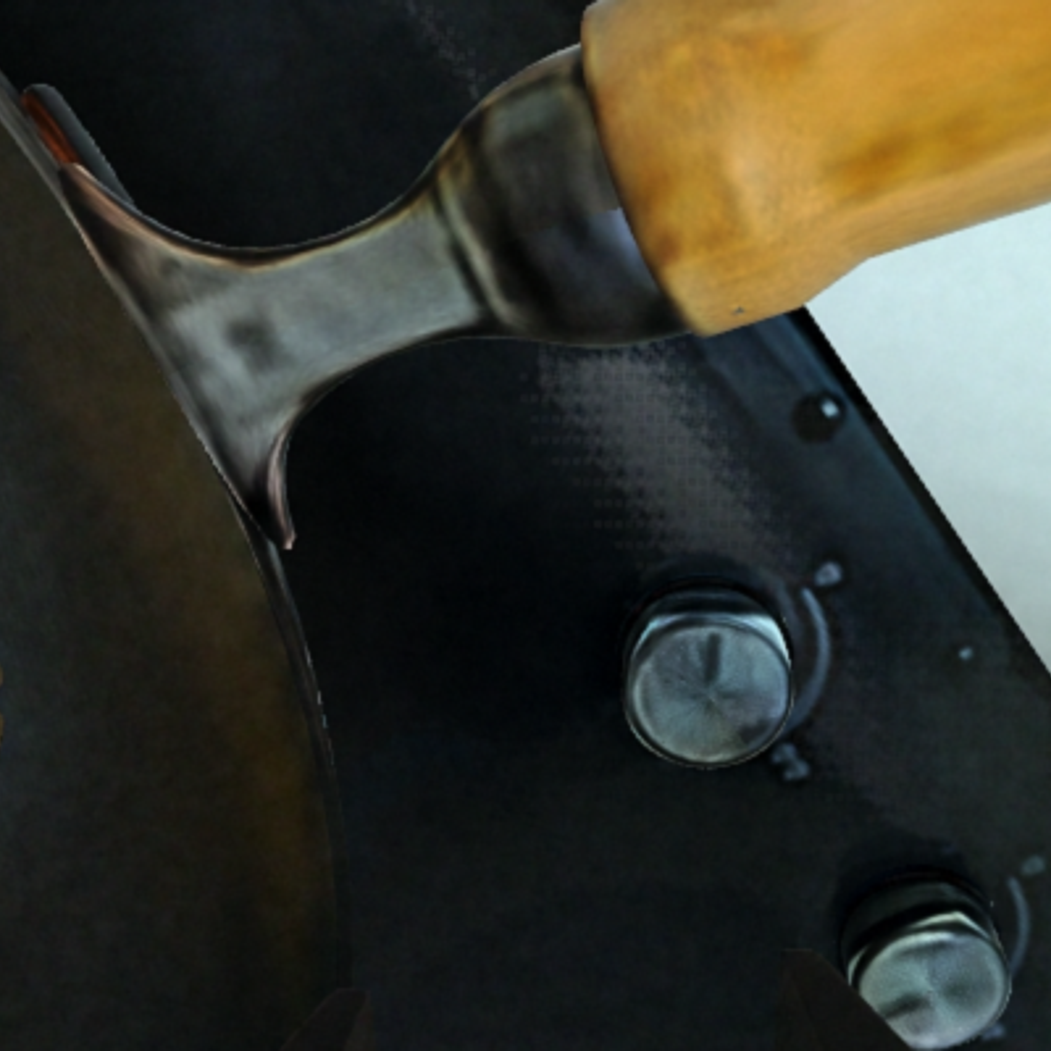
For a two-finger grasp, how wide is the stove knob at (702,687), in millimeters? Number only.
39
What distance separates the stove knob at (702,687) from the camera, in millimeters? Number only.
296
